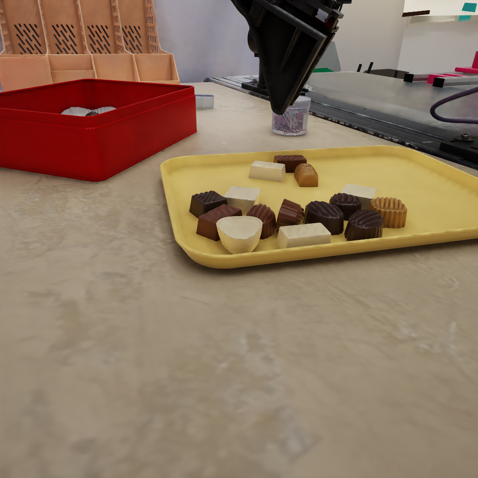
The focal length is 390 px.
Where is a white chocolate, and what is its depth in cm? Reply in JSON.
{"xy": [235, 230], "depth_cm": 27.4}
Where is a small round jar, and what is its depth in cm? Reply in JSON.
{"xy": [298, 117], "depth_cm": 57.3}
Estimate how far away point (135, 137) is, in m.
0.443
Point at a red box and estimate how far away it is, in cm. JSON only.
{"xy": [129, 126], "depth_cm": 43.0}
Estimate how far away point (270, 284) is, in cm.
24.9
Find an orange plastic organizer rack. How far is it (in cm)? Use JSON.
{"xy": [38, 67], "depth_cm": 69.5}
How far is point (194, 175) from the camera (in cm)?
41.3
